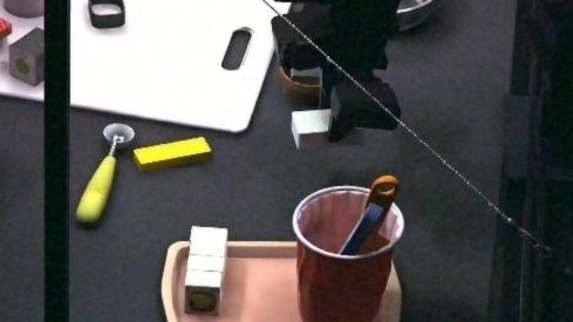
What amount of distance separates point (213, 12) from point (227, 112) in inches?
7.05

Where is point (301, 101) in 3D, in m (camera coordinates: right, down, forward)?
(0.016, -0.062, 3.131)

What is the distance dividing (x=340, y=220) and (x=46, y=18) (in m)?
0.45

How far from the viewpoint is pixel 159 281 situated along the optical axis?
2.90 metres

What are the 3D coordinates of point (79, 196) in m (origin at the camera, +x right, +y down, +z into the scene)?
(-0.206, 0.035, 2.999)

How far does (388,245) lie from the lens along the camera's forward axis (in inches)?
109.20

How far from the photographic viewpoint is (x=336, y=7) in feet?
9.54

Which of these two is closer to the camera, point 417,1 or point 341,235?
point 341,235

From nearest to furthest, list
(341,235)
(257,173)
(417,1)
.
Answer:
1. (341,235)
2. (257,173)
3. (417,1)

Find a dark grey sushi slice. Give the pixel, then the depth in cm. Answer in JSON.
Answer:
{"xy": [25, 54], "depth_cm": 311.0}

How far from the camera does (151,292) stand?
2889 mm

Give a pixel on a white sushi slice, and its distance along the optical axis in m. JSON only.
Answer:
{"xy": [195, 264], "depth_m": 2.860}

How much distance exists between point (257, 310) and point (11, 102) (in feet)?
1.34

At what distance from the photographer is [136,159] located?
3040mm

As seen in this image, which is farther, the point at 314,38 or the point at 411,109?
the point at 411,109

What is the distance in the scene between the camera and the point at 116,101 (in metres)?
3.12

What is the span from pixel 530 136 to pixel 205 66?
1.158 feet

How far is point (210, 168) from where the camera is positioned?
3.04 metres

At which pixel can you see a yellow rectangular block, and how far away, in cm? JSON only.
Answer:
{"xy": [164, 152], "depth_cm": 304.4}

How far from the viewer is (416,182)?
119.82 inches
